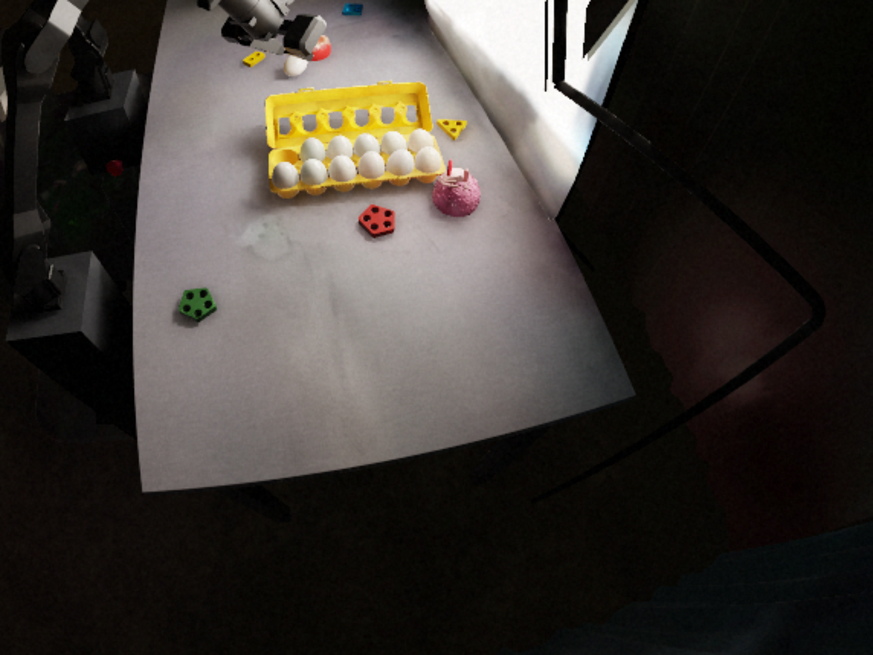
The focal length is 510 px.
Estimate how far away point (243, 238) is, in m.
0.709
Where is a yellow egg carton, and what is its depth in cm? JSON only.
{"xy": [374, 96], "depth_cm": 84.3}
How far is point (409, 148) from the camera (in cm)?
79.0
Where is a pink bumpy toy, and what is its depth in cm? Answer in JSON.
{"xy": [460, 190], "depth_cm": 72.5}
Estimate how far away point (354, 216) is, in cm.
74.2
